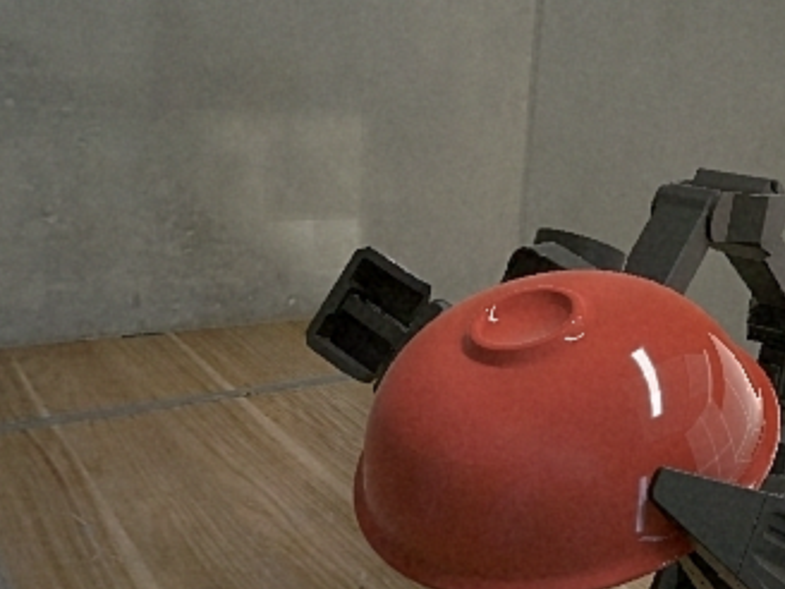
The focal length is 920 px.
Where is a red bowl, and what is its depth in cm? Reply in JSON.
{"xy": [467, 475], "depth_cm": 29.5}
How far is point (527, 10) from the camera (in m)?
1.253
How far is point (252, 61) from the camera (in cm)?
106.5
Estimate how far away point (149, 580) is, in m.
0.616
